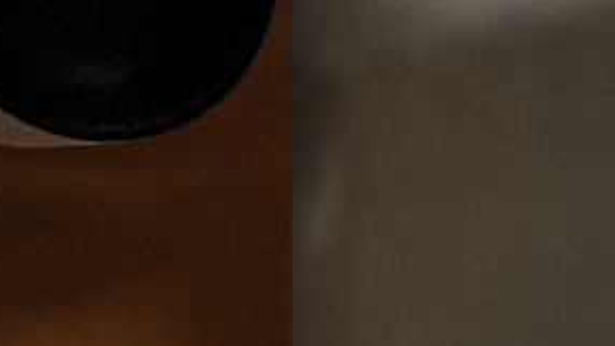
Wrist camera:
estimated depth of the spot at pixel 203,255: 464 mm
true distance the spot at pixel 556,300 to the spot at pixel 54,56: 152 mm
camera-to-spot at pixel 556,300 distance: 387 mm
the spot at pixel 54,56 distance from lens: 406 mm
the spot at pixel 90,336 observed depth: 440 mm
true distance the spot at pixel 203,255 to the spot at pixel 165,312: 23 mm
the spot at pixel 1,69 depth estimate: 424 mm
